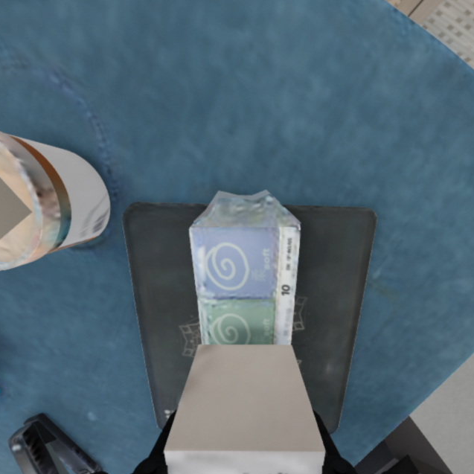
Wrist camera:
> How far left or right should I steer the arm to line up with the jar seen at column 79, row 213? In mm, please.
120 to the left
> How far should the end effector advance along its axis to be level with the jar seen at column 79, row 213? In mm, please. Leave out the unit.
20
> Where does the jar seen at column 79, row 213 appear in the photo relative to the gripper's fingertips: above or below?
above
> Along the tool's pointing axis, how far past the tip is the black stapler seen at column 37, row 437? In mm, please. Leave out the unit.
126
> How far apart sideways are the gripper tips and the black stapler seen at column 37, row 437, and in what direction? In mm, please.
246 to the left
